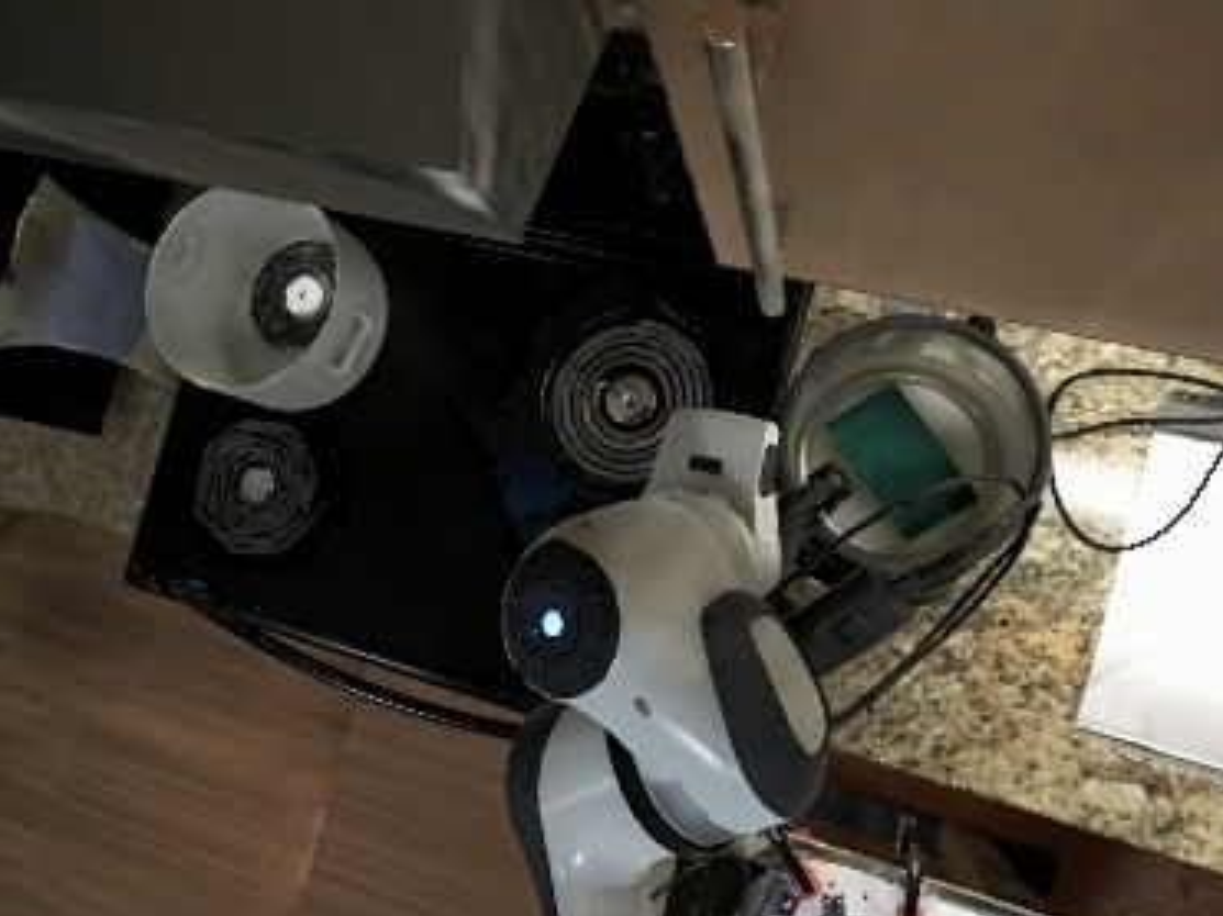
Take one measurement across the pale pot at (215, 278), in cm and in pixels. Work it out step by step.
True size ≈ 27.3 cm
Edge pixels: (152, 264), (385, 335)
Size in pixels = √((385 − 152)² + (335 − 264)²) = 244 px
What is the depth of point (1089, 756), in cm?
92.9
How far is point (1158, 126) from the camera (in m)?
0.25
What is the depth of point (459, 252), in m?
1.07
